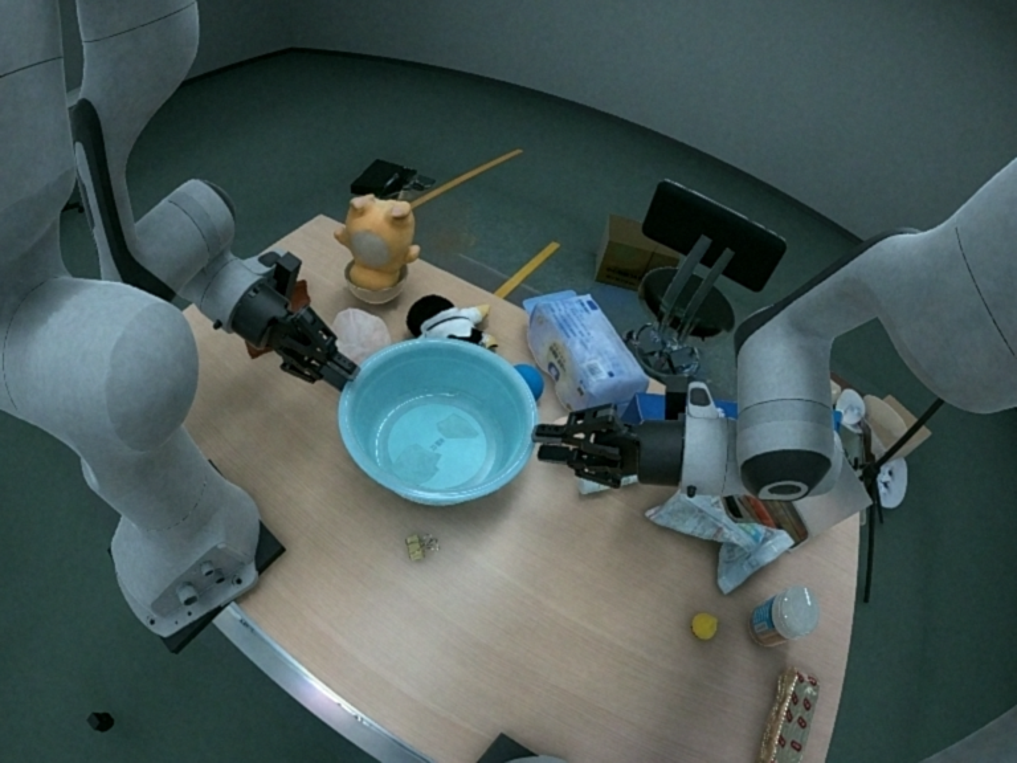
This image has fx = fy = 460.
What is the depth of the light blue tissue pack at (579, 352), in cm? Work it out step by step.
True size ~ 12.4 cm
Opposite edges: (549, 374), (614, 329)
Apparent size = sqrt((614 - 549)**2 + (374 - 329)**2) = 79 px
Distance = focal length * true size / apparent size = 460 * 12.4 / 79 = 72.2 cm
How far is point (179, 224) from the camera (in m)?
0.382
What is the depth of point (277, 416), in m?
0.612
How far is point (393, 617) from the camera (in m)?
0.472
